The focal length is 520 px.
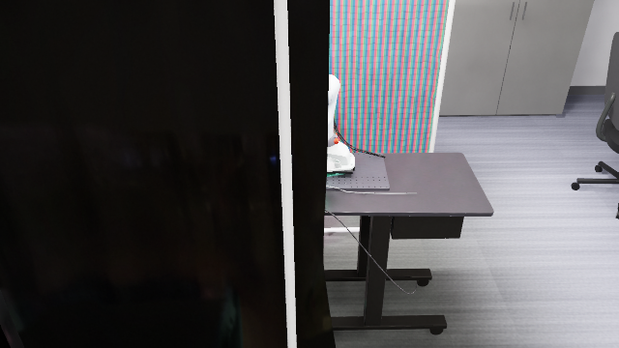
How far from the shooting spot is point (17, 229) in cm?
156.2

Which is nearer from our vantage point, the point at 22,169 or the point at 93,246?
the point at 22,169

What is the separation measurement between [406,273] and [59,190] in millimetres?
1913

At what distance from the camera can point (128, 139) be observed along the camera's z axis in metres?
1.441

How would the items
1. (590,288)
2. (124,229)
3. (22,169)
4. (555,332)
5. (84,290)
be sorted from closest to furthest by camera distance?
1. (22,169)
2. (124,229)
3. (84,290)
4. (555,332)
5. (590,288)

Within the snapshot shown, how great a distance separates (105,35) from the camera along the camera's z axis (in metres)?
1.282

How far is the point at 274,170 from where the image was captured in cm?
153.1

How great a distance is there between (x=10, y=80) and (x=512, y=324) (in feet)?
8.152

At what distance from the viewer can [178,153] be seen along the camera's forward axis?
146.2 centimetres

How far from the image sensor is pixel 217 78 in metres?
1.354

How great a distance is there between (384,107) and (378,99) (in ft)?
0.220

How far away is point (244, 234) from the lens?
5.364 ft

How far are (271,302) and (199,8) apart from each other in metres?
1.027

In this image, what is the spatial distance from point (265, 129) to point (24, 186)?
2.346 feet

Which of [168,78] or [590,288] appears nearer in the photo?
[168,78]

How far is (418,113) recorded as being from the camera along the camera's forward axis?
10.098 ft

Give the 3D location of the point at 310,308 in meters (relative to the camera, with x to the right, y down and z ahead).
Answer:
(0.005, 0.489, 1.875)

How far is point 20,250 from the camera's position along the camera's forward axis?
1.603 m

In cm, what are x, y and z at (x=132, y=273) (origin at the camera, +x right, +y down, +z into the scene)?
(-58.2, 32.7, 170.4)

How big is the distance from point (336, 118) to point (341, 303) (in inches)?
42.08

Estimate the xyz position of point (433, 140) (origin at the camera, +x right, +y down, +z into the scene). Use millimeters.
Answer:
(764, -205, 3178)

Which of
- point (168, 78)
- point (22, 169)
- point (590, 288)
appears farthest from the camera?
point (590, 288)

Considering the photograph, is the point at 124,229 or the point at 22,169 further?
the point at 124,229
